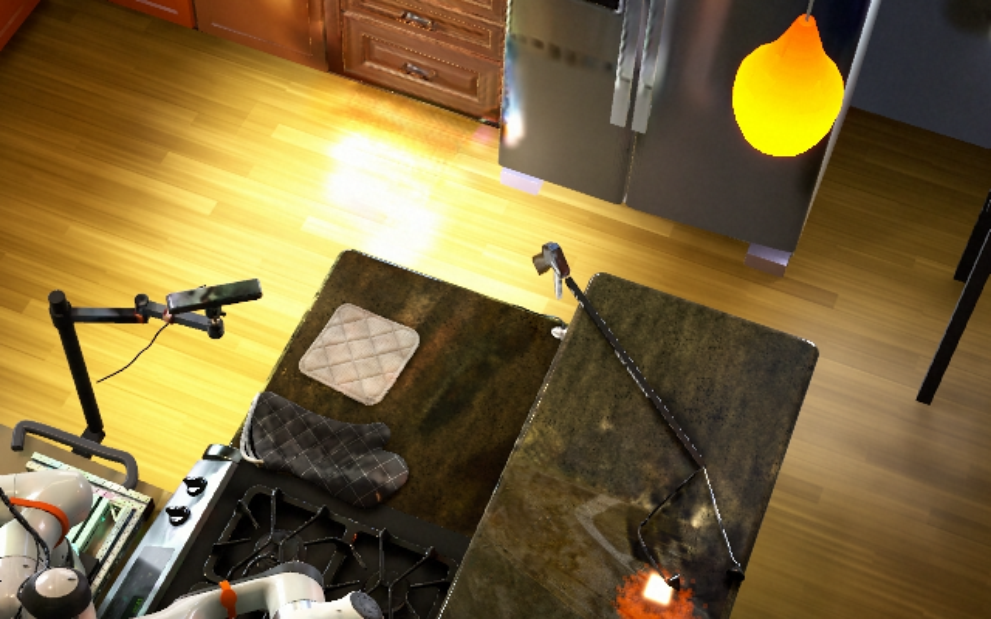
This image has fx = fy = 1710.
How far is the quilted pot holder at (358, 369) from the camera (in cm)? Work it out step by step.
Actual size ≈ 19.9 cm
Opposite edges: (323, 328), (397, 377)
Size in pixels = √((397 - 323)² + (377 - 328)²) = 89 px
Depth = focal length × actual size / size in pixels = 1710 × 19.9 / 89 = 382.3 cm
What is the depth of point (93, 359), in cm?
468.2
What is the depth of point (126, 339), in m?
4.723
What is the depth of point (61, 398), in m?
4.607
